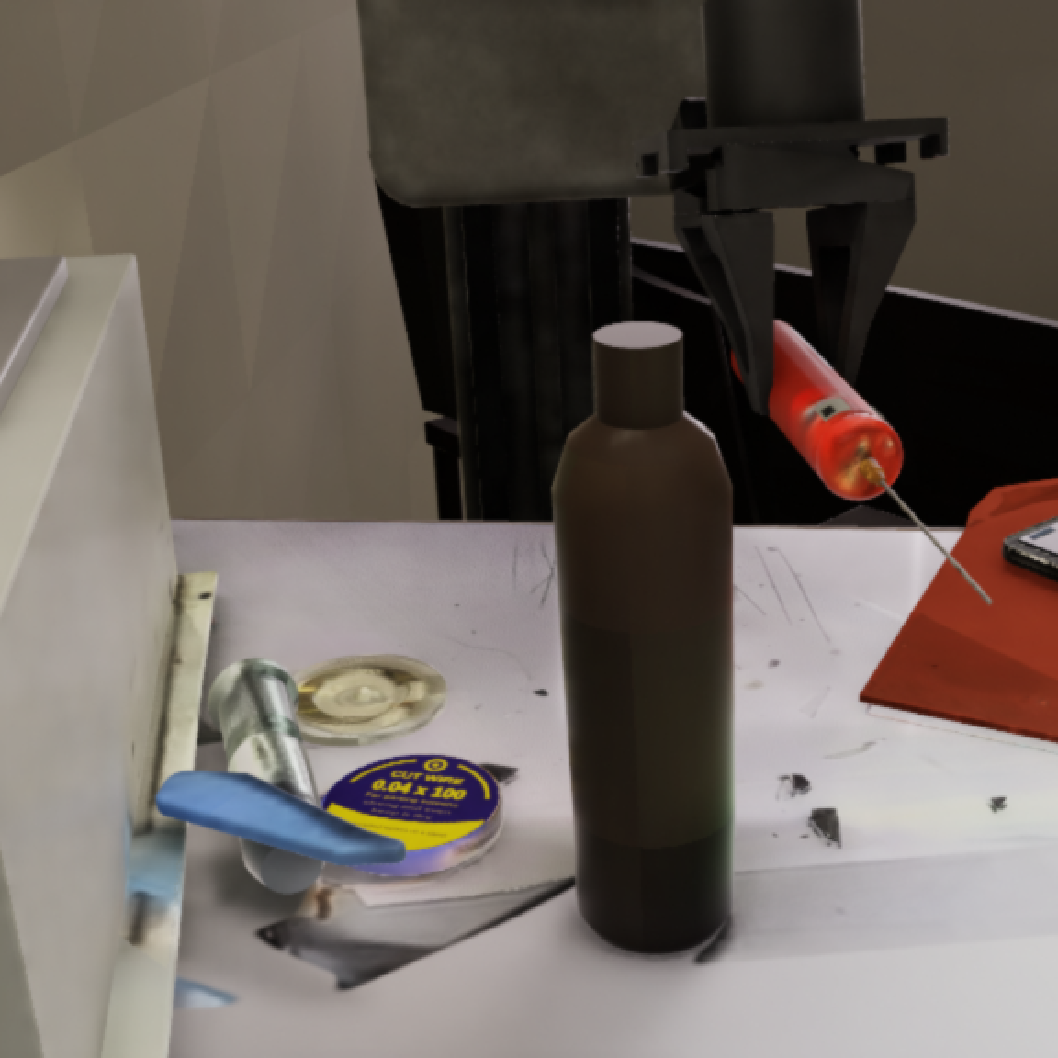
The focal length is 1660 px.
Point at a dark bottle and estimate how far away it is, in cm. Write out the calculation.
Location: (641, 748)
Edge pixels: (640, 321), (647, 953)
Apparent span = sqrt((647 - 640)^2 + (953 - 321)^2) = 632 px
Physical span: about 15.7 cm
Distance from the camera = focal length * physical span / apparent span = 1660 * 15.7 / 632 = 41.2 cm
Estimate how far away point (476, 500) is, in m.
0.97
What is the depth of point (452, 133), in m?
0.76
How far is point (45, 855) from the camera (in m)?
0.32
